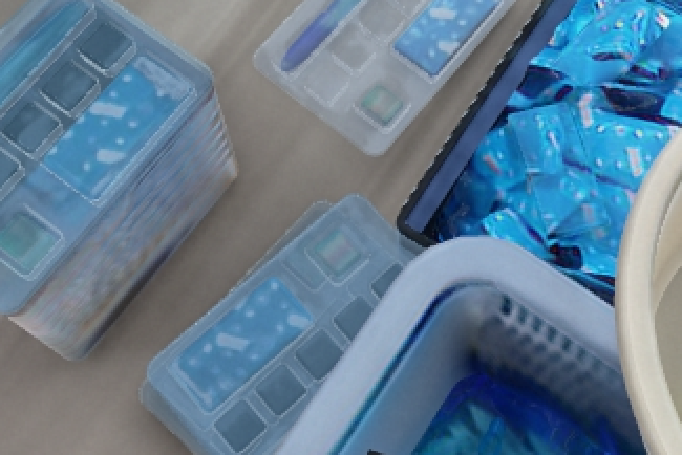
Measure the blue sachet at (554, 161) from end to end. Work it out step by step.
True size ≈ 7.2 cm
Edge pixels: (536, 106), (577, 232)
Apparent size = sqrt((577 - 536)^2 + (232 - 106)^2) = 133 px
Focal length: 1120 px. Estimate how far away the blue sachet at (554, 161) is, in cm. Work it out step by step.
Distance from the camera = focal length * true size / apparent size = 1120 * 7.2 / 133 = 60.6 cm
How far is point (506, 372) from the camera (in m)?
0.600
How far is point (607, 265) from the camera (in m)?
0.569
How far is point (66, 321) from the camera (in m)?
0.579
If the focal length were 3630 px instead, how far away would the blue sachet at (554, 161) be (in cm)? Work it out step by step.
Distance from the camera = focal length * true size / apparent size = 3630 * 7.2 / 133 = 196.5 cm
